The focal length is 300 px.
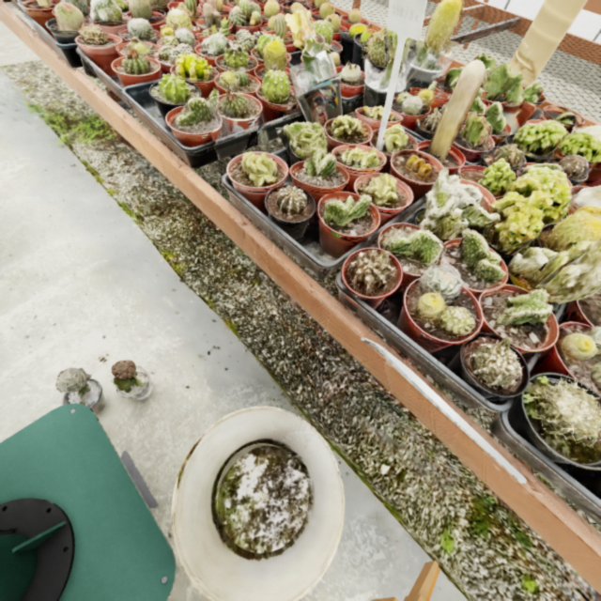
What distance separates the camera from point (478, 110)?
0.722 m

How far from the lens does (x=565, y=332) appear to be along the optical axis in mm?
391

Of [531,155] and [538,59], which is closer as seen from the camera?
[531,155]

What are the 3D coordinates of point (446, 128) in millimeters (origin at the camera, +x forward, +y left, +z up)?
(547, -264, 312)

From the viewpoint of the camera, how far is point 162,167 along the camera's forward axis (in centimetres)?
65.2

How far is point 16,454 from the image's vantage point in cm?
68.8

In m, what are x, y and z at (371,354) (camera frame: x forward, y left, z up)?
(0.437, -0.102, -0.078)

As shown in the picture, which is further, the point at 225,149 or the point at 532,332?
the point at 225,149

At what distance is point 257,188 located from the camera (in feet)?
1.557

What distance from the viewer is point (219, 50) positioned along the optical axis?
737mm

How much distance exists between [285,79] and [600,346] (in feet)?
2.290

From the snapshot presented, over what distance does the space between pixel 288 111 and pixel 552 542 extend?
831 mm

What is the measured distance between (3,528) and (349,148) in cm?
102.3

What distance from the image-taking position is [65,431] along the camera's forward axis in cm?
72.2

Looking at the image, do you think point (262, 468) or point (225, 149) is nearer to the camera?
point (225, 149)

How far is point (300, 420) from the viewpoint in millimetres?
676

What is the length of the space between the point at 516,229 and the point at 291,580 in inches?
29.56

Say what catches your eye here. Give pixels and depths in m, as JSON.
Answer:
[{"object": "white bucket", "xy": [233, 497], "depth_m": 0.875}, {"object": "grafted cactus", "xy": [318, 94], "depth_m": 0.600}, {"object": "brown pot", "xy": [349, 227], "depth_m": 0.466}, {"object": "small dark pot", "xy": [486, 364], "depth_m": 0.338}]
